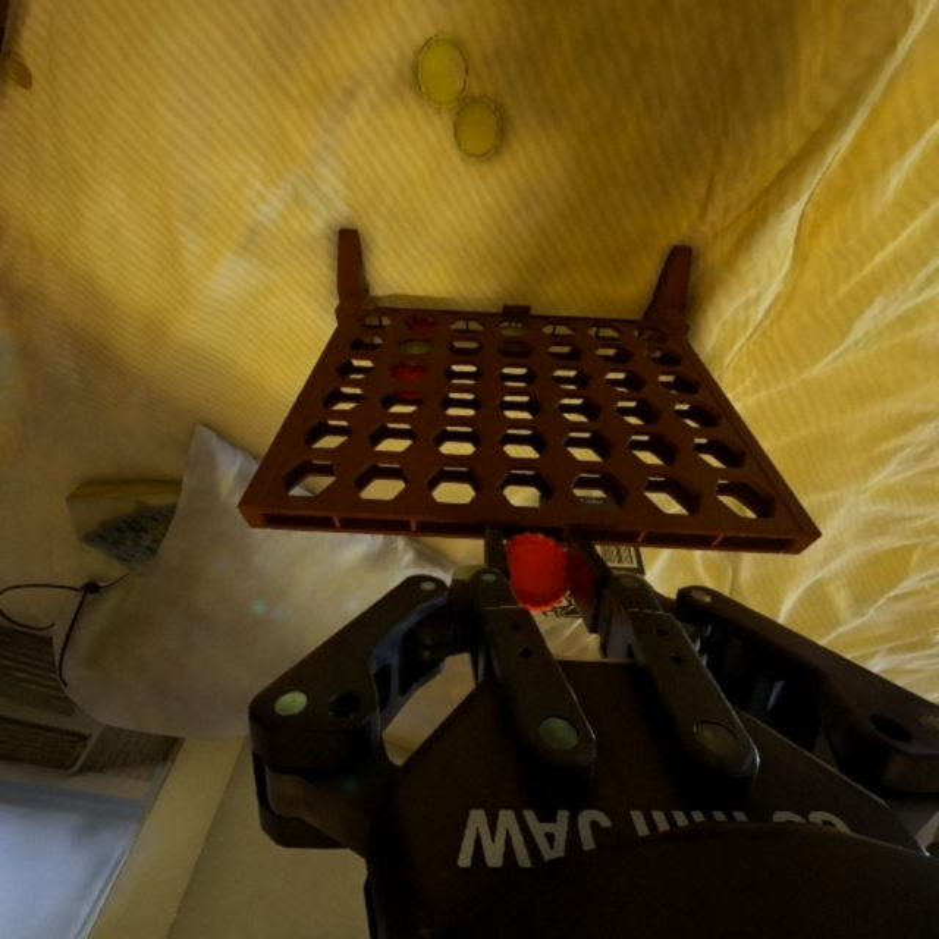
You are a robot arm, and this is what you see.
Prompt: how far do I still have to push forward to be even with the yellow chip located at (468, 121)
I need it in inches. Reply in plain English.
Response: Approx. 6.0 inches.

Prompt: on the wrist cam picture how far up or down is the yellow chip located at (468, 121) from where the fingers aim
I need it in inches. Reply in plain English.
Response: 9.4 inches up relative to the gripper axis.

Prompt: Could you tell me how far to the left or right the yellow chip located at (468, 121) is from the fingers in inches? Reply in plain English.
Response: Close to 1.1 inches to the left.

